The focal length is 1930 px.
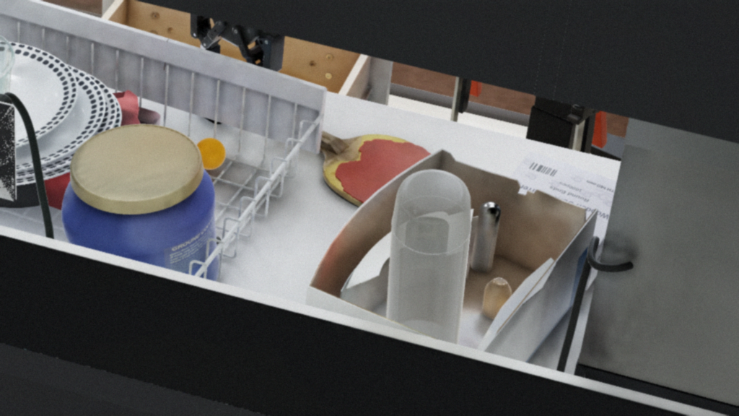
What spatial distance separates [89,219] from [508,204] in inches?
19.89

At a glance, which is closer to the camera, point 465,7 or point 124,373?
point 465,7

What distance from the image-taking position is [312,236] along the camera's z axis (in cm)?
235.3

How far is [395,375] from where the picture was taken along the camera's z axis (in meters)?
2.01

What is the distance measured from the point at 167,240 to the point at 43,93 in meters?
0.35

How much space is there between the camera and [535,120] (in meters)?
3.03

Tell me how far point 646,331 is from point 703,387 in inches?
3.64

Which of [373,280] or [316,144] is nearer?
[373,280]

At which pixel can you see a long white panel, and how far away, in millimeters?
(104, 45), 2477 millimeters

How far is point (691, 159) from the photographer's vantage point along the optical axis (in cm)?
195.3

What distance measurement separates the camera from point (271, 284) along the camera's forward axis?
2.27 m

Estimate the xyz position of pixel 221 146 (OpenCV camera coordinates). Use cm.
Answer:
(-18.4, -7.7, 241.6)

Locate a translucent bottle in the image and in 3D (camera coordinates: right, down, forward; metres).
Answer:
(443, 222), at (0.077, 0.015, 2.005)

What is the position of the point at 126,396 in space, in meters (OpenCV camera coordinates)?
(-0.268, 0.208, 2.136)

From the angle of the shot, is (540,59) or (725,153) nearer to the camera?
(540,59)

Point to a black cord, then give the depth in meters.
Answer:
(598, 266), 2.025 meters

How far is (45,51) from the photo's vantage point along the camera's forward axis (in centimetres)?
251.4

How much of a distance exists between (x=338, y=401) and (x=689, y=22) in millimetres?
604

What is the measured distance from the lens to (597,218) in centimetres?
232.7

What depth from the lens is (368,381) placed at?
2024 mm
